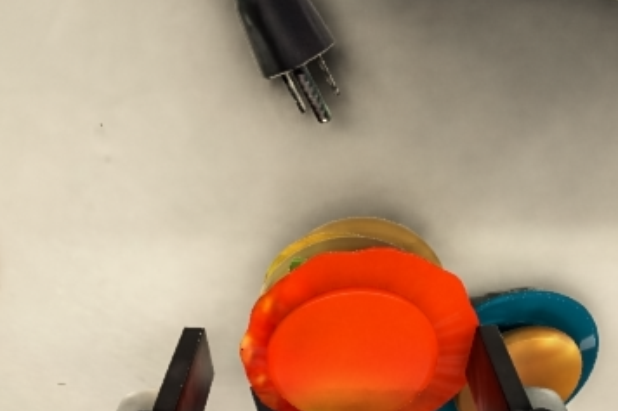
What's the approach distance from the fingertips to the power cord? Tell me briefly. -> 1.3 centimetres forward.
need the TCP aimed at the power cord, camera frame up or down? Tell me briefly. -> I'd say up.
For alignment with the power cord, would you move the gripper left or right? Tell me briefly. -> Left, no doubt.
